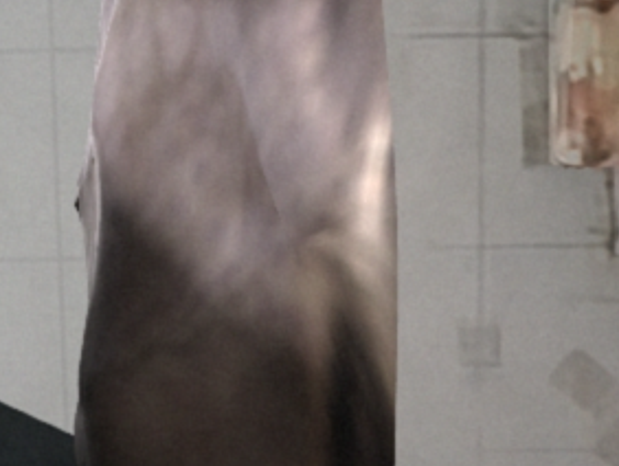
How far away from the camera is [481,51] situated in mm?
1467

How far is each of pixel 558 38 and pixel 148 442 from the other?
137.9cm

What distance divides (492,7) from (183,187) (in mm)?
1423

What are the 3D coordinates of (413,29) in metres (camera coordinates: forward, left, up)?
(1.464, -0.099, 0.193)

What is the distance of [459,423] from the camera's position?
4.922 feet

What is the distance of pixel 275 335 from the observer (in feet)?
0.202

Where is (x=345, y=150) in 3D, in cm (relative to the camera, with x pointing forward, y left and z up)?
(5.4, -0.1, 0.3)

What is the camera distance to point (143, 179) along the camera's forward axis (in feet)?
0.230

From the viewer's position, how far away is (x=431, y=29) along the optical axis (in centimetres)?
146.5

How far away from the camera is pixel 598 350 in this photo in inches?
58.89

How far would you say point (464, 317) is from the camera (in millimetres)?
1491

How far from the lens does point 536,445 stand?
4.933 ft

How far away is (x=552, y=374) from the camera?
1497 mm

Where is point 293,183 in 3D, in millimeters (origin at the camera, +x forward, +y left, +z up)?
(58, 1, 2)
